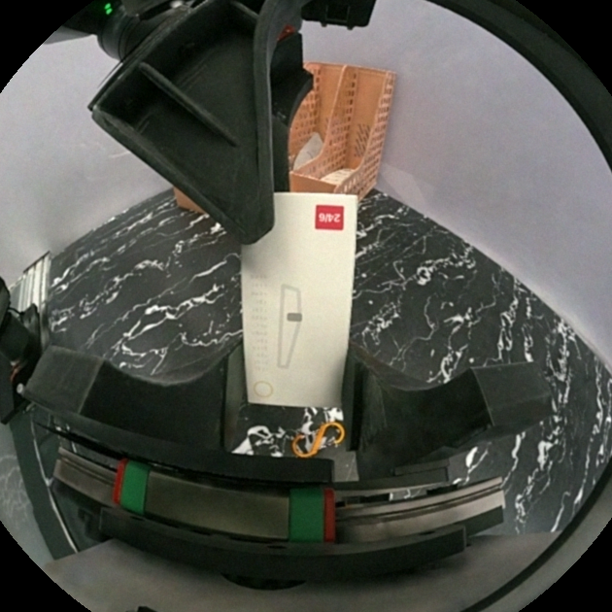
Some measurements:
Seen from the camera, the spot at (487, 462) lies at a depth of 7.7 inches.
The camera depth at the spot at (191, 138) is 2.7 inches.
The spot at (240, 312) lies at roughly 12.2 inches from the camera.
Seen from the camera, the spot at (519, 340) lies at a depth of 11.6 inches.
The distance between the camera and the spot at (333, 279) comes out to 4.6 inches.
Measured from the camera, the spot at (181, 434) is 2.5 inches away.
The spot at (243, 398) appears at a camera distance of 9.6 inches.
